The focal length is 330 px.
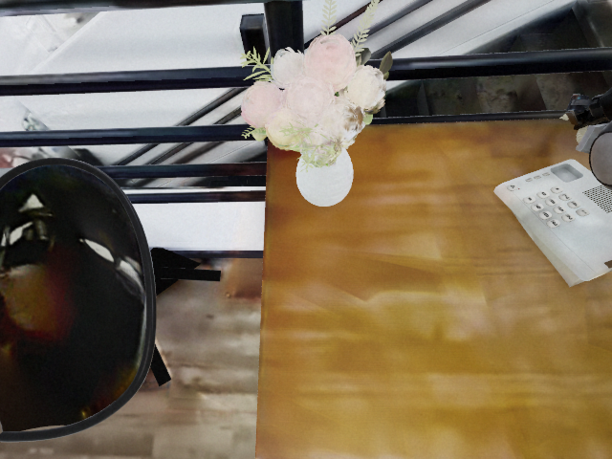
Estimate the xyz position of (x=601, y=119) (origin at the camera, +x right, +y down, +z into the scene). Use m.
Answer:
(0.490, -0.183, 0.555)

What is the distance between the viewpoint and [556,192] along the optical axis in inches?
23.24

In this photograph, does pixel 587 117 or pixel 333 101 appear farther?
pixel 587 117

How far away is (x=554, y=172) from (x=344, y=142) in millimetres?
504

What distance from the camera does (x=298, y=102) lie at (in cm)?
35.0

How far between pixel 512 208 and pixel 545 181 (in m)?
0.086

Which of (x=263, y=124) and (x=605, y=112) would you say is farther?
(x=605, y=112)

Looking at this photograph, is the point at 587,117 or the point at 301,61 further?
the point at 587,117

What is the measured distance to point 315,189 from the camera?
1.836 feet

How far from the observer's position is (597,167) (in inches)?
16.15

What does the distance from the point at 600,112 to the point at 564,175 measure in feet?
0.387

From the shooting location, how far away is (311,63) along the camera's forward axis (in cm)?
35.3

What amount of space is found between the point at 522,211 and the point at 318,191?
35.7cm

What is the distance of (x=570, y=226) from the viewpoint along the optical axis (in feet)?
1.805

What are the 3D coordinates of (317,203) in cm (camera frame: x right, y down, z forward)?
(2.3, -4.8, 59.7)

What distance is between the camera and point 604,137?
39.5 centimetres

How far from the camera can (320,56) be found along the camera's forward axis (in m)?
0.347
